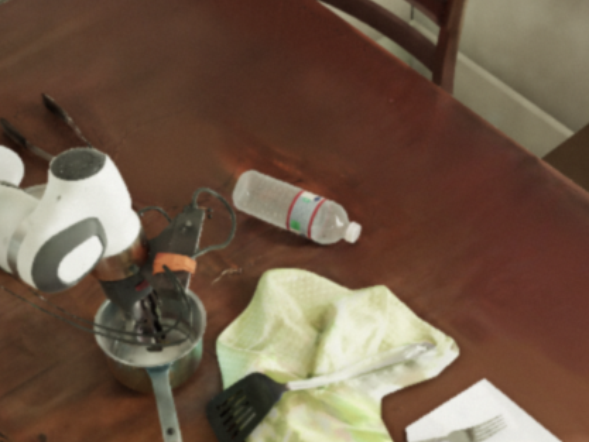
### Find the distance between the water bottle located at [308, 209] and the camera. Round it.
2.3 m.

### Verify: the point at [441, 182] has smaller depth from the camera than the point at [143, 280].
no

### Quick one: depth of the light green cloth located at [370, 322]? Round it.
It's 2.2 m away.

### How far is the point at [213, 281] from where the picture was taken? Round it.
Roughly 2.3 m from the viewpoint.

